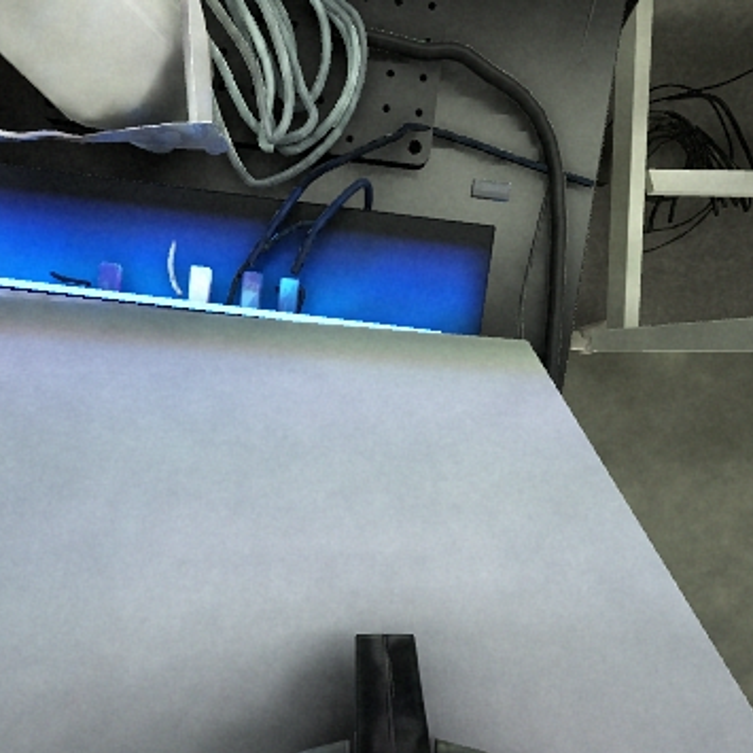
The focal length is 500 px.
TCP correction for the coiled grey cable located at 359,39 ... 0.5 cm to the left / 28.0 cm up
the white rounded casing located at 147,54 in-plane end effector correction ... 12.9 cm to the left / 23.3 cm up
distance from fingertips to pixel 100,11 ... 37.1 cm
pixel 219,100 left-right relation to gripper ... left
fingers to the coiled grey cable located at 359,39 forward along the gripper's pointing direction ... 30.1 cm
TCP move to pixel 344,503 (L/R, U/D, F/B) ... 1.0 cm to the left / 1.7 cm up / 6.0 cm forward
